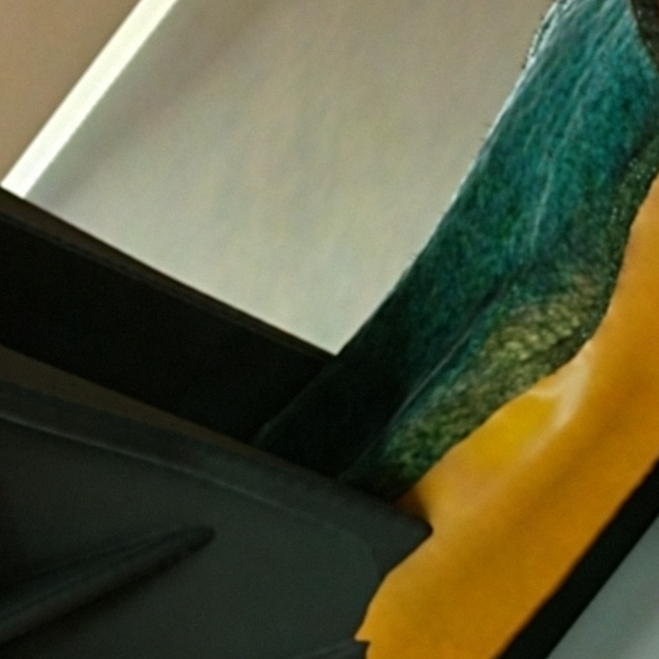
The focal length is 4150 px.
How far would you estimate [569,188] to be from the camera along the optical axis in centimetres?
49.0

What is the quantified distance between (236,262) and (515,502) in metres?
0.440

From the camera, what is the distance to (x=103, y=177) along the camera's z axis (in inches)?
42.88

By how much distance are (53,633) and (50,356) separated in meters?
0.054

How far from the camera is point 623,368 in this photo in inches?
19.35

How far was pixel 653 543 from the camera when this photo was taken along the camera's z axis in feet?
2.036

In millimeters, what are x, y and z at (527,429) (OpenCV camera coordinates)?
(24, 12, 496)

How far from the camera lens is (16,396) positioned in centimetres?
47.5

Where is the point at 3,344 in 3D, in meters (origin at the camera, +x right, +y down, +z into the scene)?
(-0.042, 0.002, 0.536)

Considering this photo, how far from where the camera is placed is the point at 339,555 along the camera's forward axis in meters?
0.497

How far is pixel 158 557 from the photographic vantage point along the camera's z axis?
49.0 centimetres

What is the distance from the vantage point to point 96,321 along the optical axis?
1.755 feet

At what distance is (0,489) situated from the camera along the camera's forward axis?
1.597 feet

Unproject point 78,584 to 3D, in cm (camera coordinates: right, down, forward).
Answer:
(-2.9, 3.0, 48.7)
